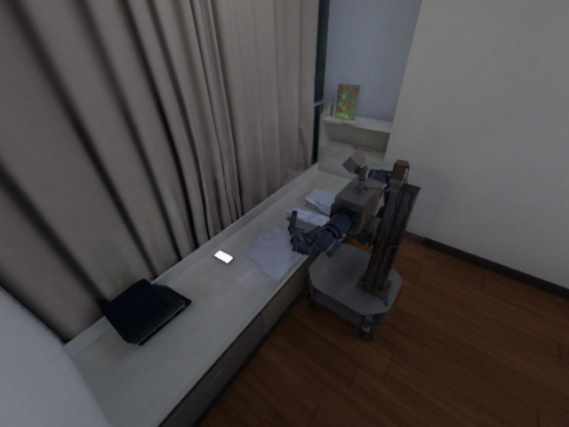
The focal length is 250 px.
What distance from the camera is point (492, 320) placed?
1987 millimetres

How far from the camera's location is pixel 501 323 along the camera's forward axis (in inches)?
77.55

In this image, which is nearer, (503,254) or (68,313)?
(68,313)

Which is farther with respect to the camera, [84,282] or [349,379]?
[349,379]

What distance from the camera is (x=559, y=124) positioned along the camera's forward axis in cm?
167.2

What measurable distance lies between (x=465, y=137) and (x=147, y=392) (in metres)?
2.643

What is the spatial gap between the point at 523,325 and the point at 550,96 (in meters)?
1.606

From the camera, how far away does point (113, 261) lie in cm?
138.0

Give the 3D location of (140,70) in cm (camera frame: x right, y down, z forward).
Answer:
(-68.8, -67.8, 114.9)

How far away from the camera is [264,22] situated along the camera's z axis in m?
1.647

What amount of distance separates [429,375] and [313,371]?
759 millimetres

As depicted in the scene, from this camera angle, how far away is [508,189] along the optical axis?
1.997 metres

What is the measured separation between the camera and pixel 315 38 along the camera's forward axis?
2.089 m

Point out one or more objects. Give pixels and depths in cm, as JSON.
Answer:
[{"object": "green floral bag", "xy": [348, 112], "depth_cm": 251.4}, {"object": "folded dark cloth", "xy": [150, 304], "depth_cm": 135.2}, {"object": "drawer", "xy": [175, 418], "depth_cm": 122.0}]

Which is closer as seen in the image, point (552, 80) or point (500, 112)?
point (552, 80)

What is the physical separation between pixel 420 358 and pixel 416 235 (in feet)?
4.036

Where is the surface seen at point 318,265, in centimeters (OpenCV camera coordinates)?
(25.2, 39.9, 190.7)

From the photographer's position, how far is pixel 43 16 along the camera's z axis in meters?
0.815
